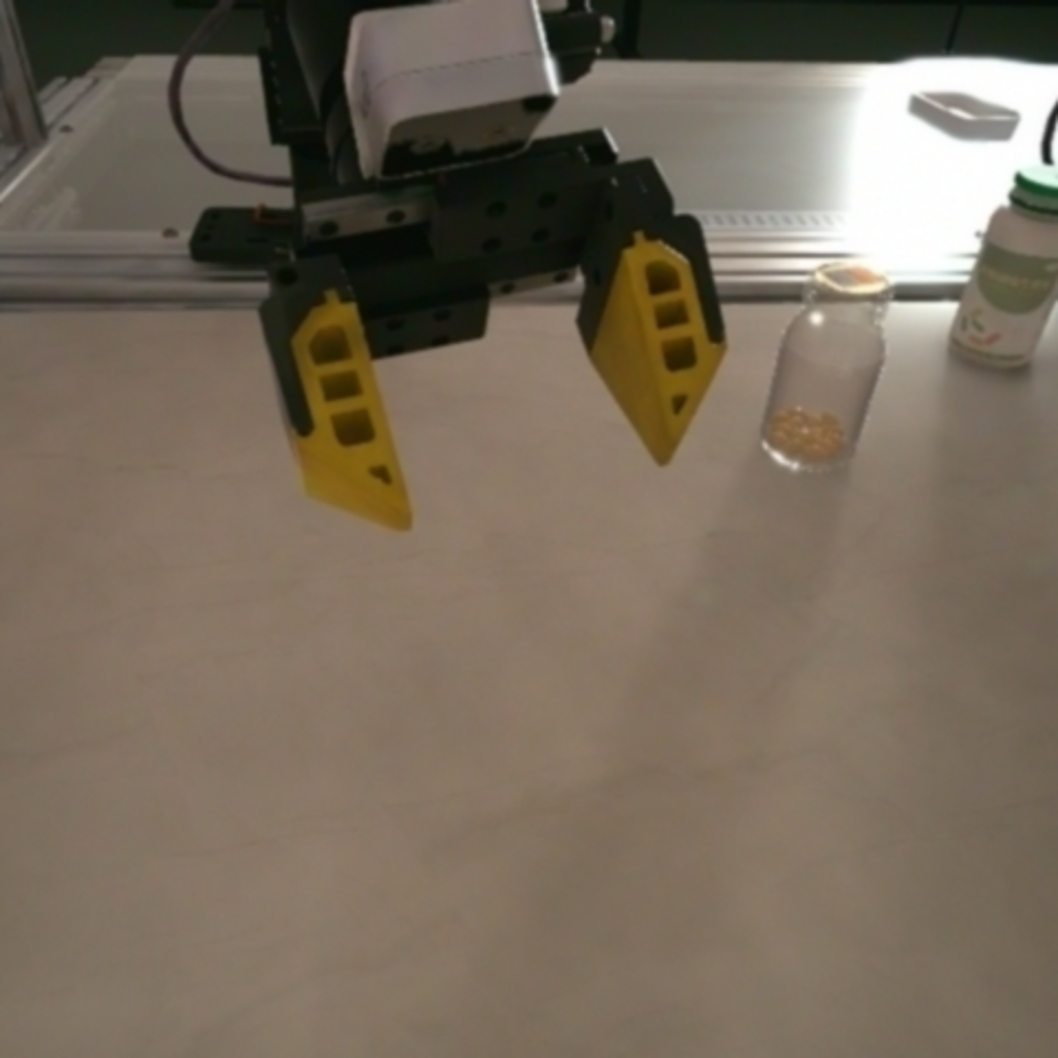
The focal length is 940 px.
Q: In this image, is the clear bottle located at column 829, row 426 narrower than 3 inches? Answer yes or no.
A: Yes
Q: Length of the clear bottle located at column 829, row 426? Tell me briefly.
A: Roughly 3.0 inches.
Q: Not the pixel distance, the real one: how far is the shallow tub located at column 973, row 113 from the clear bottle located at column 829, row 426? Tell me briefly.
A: About 27.4 inches apart.
